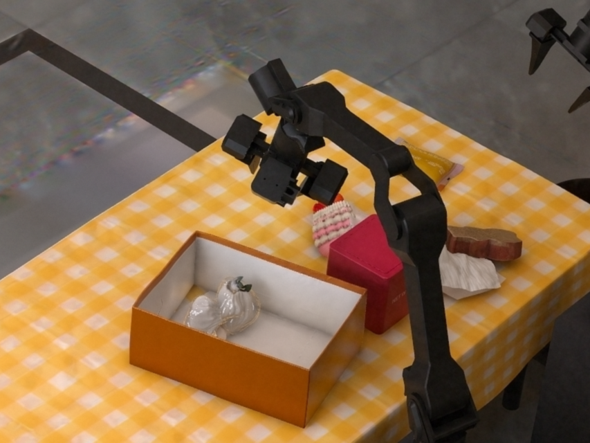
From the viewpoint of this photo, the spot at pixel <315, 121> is 3.0 m away.
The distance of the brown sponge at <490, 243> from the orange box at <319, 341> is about 0.3 m.
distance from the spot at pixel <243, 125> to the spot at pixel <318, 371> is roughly 0.4 m
